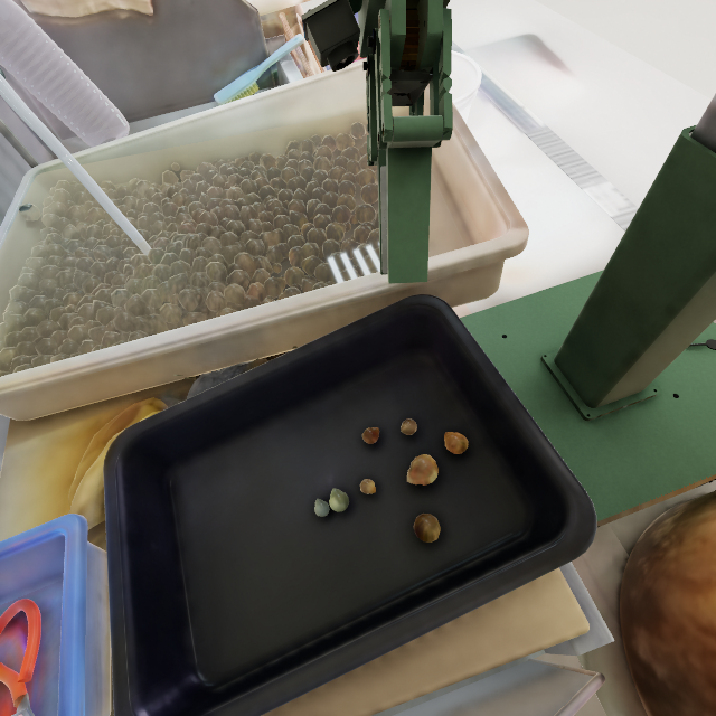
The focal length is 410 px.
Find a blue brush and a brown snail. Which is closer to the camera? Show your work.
Blue brush: pixel (248, 85), depth ≈ 89.5 cm
Brown snail: pixel (421, 464), depth ≈ 34.0 cm
Compare the depths: 34.0 < 89.5
Answer: brown snail
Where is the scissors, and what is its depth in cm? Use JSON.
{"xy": [34, 611], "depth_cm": 34.4}
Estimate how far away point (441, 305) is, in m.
0.377
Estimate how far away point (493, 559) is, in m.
0.290
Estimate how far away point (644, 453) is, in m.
0.836
